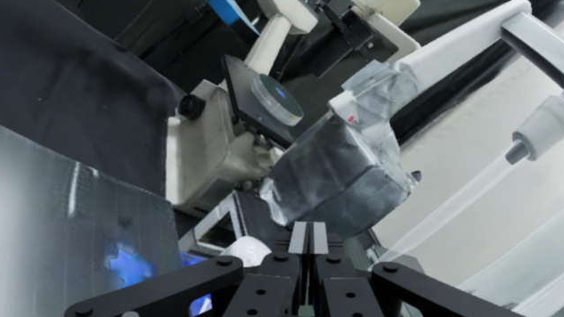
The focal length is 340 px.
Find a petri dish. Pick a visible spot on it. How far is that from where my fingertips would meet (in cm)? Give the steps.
Where the fingertips would meet: pixel (308, 247), depth: about 14.8 cm
Petri dish: pixel (255, 90), depth: about 45.7 cm
Ahead = object depth - fingertip depth = 45.7 - 14.8 = 30.9 cm
Right of the fingertips: about -9.0 cm
Down from the fingertips: about -15.2 cm
Total distance = sqrt(ahead^2 + right^2 + down^2) = sqrt(30.9^2 + (-9.0)^2 + (-15.2)^2) = 35.6 cm
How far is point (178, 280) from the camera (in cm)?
8.9
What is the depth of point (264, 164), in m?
0.432
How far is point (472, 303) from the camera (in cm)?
8.3
